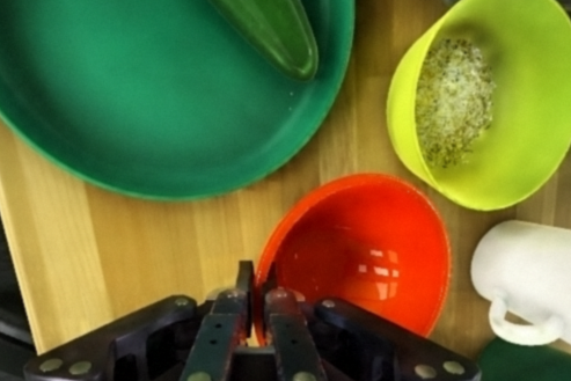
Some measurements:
**In the tool frame, where vertically is the dried flakes at (444, 132) compared with the gripper's line of pointing in cm? Roughly is fine. Tell me briefly.**
A correction of 7 centimeters up.

**How much does the wrist need to advance for the fingertips to be even with the white mug in cm? Roughly is fine. Tell me briefly.**
Still 4 centimeters.

**How far does the hand have to reach forward to get level with the dried flakes at (444, 132) in cm? Roughly is fine. Tell me briefly.**
8 centimeters from the fingertips.

**In this picture, the white mug is left of the gripper or right? Tell me briefly.**
Confirmed: right.

